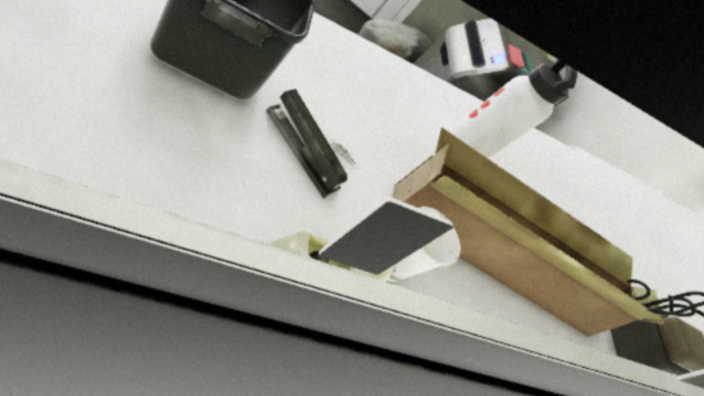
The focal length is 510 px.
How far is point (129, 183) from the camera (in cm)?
61.0
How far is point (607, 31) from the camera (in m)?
0.28
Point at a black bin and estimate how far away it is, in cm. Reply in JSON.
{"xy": [215, 23], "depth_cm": 66.9}
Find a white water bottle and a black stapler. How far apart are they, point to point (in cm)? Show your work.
White water bottle: at (484, 124), depth: about 92.0 cm
Black stapler: at (328, 174), depth: about 75.0 cm
Difference across the image: about 29.4 cm
Depth difference = 92.0 - 75.0 = 17.0 cm
Straight-line distance = sqrt(difference across the image^2 + depth difference^2) = sqrt(29.4^2 + 17.0^2) = 34.0 cm
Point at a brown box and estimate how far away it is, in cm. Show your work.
Pixel: (520, 259)
Edge pixels: (415, 168), (638, 320)
Apparent size = sqrt((638 - 415)^2 + (320 - 168)^2) = 270 px
Physical size: about 46.0 cm
Depth = focal length * physical size / apparent size = 510 * 46.0 / 270 = 86.9 cm
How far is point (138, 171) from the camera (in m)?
0.63
